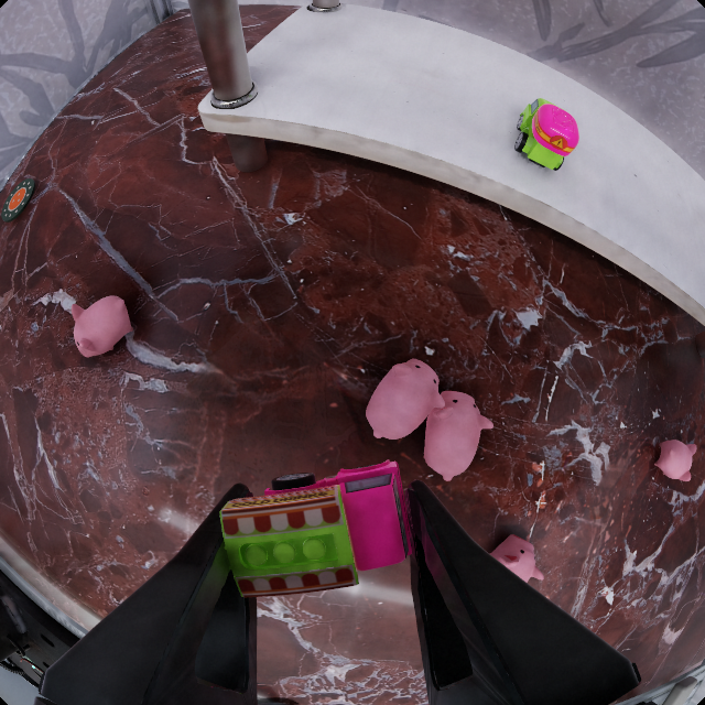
The pink toy vehicle at (267, 534) or pixel (531, 240): which one is nearer the camera? I'd say the pink toy vehicle at (267, 534).
depth of pixel (50, 393) 17.4 cm, roughly.
In this image, which is closer: pixel (219, 121) or pixel (158, 67)? Should be pixel (219, 121).
Not the pixel distance, the real one: how far is the pink toy vehicle at (267, 534) from pixel (531, 240)? My estimate is 25.2 cm.
hey which is further back, pixel (364, 666) or pixel (671, 475) That would be pixel (671, 475).
Checking: how far is pixel (521, 172) from my camera right now? Depth: 15.5 cm.
Estimate how far pixel (521, 172) lies from pixel (50, 393) in the physical scene. Close to 33.7 cm.
